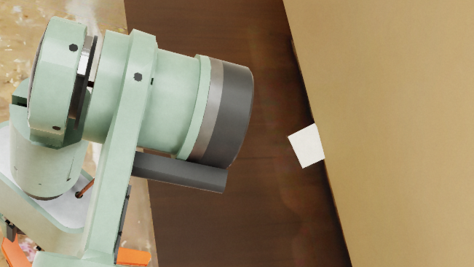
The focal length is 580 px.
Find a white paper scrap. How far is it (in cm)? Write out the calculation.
Position in the image: (310, 147)
Opposite edges: (301, 129), (316, 161)
Apparent size = sqrt((316 - 301)^2 + (161 - 129)^2) = 35 px
True size: about 10.3 cm
Depth = focal length * true size / apparent size = 580 * 10.3 / 35 = 170.7 cm
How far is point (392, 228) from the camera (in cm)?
143.7
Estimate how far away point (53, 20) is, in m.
0.273
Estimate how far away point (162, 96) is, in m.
0.274
